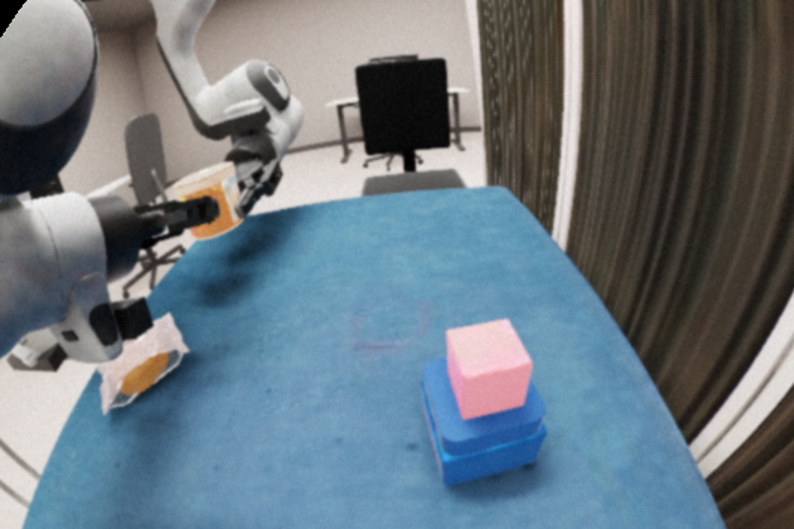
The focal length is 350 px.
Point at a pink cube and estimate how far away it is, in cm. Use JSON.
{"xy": [483, 371], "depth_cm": 15.8}
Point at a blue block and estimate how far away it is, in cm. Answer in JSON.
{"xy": [512, 446], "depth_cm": 18.0}
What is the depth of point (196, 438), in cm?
22.5
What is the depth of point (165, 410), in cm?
24.6
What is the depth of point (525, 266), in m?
0.39
